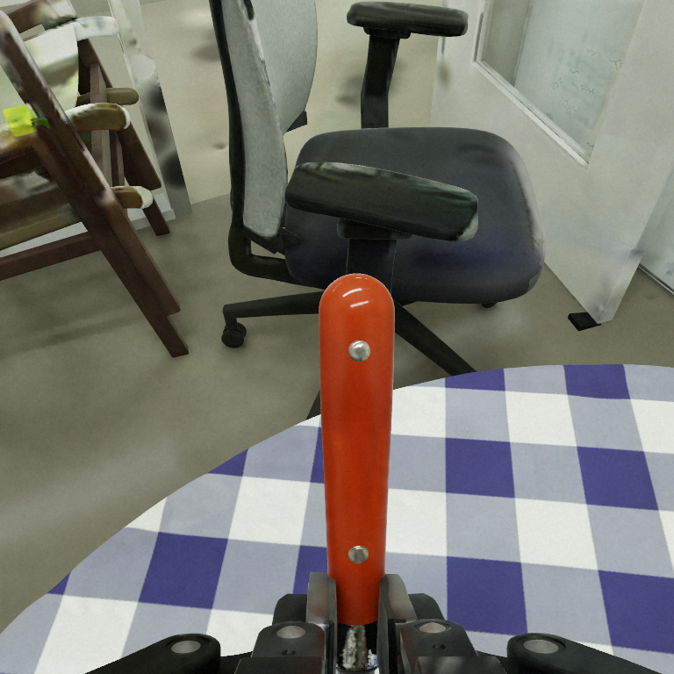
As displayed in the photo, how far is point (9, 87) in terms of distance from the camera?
1211mm

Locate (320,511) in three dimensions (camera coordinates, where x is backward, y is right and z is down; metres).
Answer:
(-0.365, -0.010, 0.109)

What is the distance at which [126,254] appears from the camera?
116.3 cm

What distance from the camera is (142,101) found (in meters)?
1.516

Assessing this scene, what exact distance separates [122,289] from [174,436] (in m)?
0.525

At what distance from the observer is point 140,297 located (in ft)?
4.105

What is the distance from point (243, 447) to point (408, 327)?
43.5 cm

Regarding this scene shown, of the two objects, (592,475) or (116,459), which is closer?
(592,475)

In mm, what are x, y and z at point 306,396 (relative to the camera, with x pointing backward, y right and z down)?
(-1334, -69, 136)

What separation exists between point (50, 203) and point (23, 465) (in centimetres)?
55.2

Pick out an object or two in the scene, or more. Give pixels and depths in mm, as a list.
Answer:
- office chair [353,184]: 706 mm
- spoon [362,477]: 136 mm

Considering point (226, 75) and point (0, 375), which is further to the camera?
point (0, 375)

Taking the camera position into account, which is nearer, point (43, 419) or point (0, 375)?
point (43, 419)

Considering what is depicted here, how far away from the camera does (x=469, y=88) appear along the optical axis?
1.757 m

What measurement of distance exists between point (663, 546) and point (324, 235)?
0.721 m

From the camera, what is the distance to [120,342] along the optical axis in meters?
1.459

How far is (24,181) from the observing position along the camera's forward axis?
1.004m

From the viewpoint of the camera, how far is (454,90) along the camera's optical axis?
1855 millimetres
